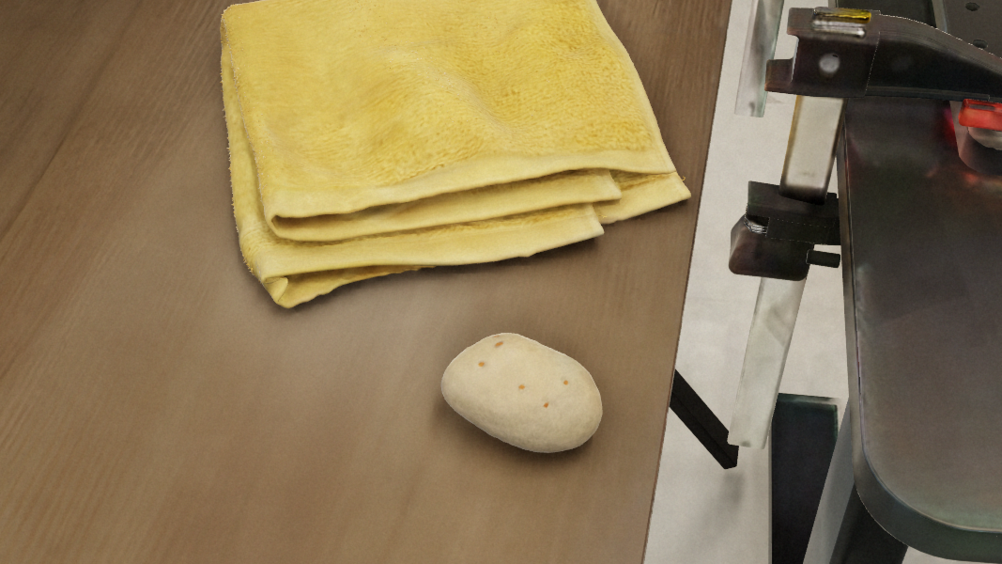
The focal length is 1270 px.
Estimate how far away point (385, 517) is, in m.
0.440
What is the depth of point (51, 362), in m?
0.485
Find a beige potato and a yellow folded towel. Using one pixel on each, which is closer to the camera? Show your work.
Beige potato: at (549, 399), depth ≈ 43.6 cm
Yellow folded towel: at (348, 182), depth ≈ 52.5 cm
Comparison: 43.6 < 52.5
Answer: beige potato
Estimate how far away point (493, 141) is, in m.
0.534
